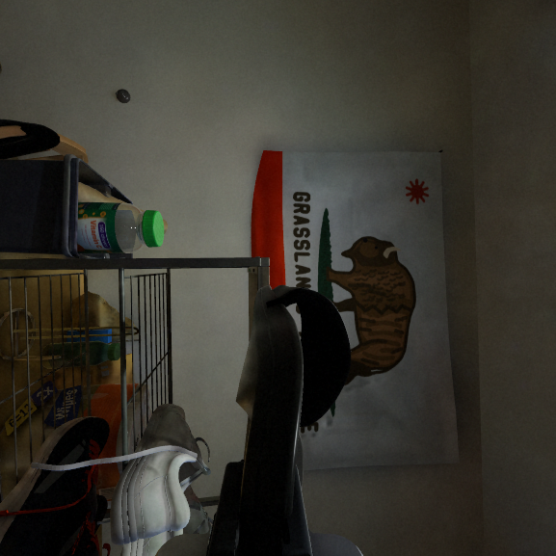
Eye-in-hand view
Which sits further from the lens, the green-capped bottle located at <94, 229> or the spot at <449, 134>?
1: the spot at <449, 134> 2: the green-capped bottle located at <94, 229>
1
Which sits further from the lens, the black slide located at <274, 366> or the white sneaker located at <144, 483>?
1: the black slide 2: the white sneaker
2
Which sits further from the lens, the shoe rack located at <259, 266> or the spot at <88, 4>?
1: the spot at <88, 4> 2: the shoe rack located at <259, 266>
1
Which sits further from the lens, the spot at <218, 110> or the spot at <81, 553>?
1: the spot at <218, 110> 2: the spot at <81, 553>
1
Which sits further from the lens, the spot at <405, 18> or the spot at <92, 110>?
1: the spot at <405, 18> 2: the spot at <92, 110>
1
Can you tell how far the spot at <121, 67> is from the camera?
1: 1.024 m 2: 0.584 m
1
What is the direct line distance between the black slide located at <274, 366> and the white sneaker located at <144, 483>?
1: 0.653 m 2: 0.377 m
2
